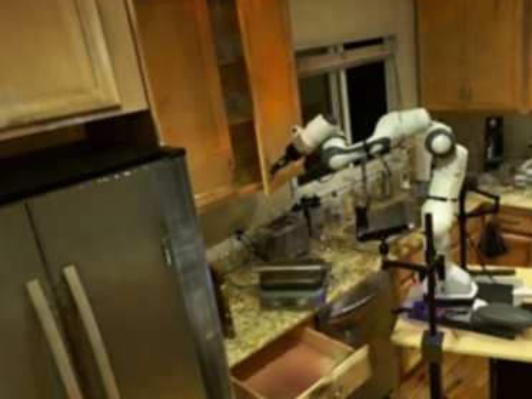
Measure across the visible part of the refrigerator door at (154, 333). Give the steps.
Physical size ≈ 44.9 cm
Edges: (75, 360), (218, 313)
Apparent size = √((218 − 75)² + (360 − 313)²) = 151 px
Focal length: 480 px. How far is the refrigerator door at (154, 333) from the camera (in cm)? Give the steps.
Distance = focal length × physical size / apparent size = 480 × 44.9 / 151 = 142.7 cm
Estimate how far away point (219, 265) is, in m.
2.52
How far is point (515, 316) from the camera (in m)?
1.73
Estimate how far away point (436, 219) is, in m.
1.85
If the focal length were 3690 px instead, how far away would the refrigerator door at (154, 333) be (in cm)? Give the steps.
Distance = focal length × physical size / apparent size = 3690 × 44.9 / 151 = 1097.2 cm
